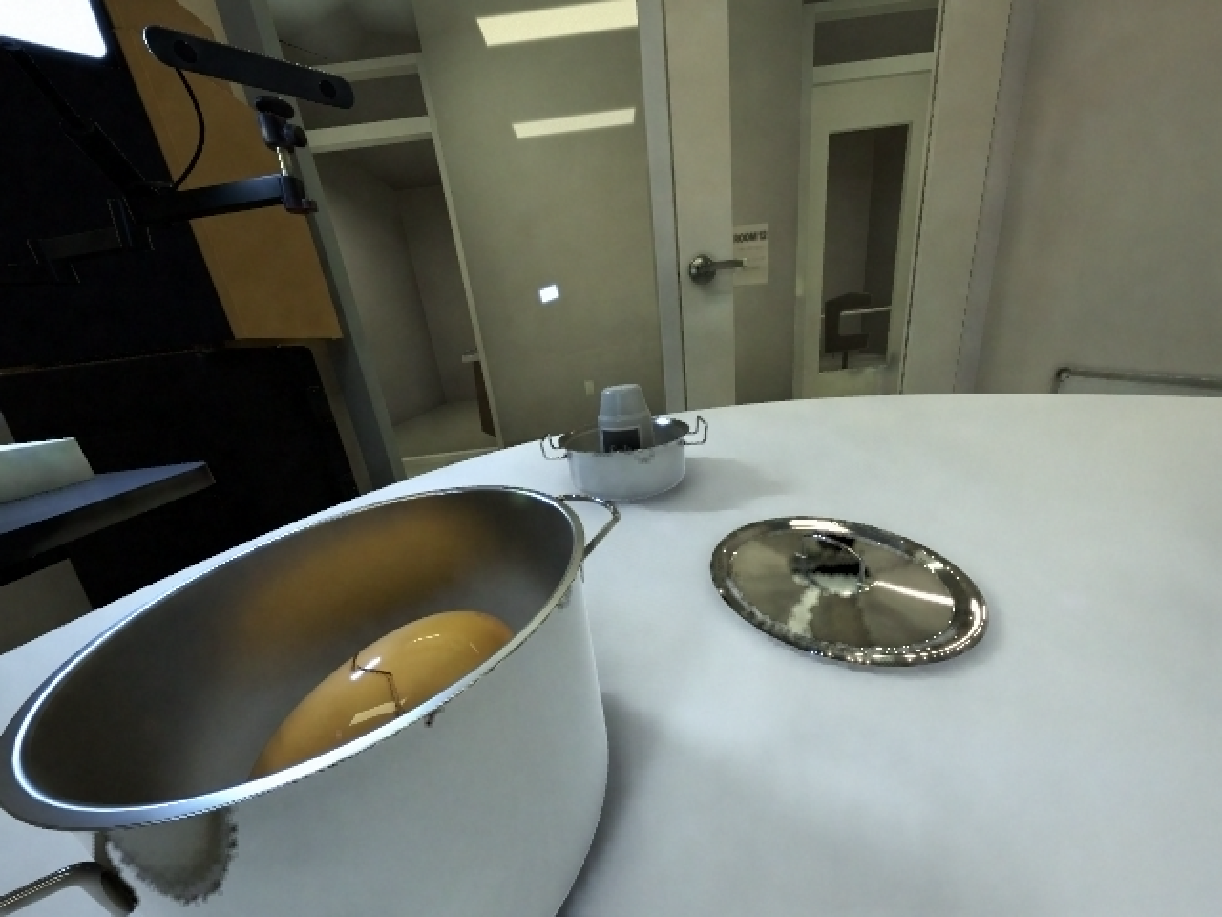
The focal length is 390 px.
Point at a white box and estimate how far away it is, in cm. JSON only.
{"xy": [67, 465], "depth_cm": 32.3}
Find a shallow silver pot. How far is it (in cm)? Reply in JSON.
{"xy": [642, 482], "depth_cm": 26.3}
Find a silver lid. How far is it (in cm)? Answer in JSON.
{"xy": [768, 572], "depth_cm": 17.5}
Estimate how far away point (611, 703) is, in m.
0.125
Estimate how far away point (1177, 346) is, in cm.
87.5
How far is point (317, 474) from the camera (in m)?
1.156
